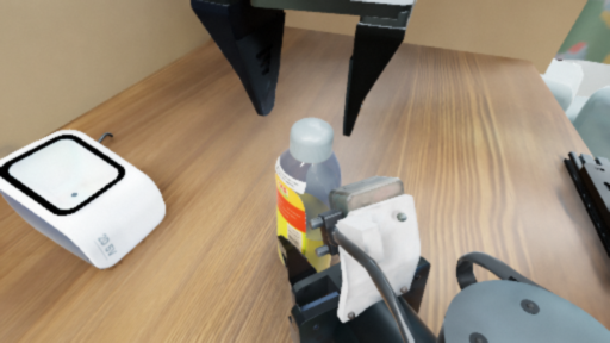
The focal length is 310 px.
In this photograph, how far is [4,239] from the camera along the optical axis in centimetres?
32.8

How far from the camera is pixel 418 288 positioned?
0.745ft

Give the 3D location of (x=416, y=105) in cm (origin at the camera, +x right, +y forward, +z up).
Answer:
(20.7, 57.9, 12.3)

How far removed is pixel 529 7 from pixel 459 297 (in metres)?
0.850

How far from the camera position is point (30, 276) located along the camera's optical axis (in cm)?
29.8

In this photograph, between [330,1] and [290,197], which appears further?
[290,197]

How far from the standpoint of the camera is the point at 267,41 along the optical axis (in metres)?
0.186

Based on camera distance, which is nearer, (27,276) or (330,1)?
(330,1)

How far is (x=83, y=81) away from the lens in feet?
1.680

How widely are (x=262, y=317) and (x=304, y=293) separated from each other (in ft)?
0.305

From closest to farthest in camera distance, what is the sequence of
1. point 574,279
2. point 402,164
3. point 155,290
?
point 155,290
point 574,279
point 402,164

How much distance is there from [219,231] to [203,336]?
110 mm

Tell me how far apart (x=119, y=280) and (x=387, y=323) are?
254 mm

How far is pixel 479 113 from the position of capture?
564mm

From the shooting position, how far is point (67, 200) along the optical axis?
0.318 metres

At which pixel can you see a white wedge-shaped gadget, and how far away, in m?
(95, 195), 0.294 m

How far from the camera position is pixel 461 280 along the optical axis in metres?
0.159

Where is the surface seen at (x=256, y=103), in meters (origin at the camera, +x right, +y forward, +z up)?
(-0.031, 0.199, 0.044)
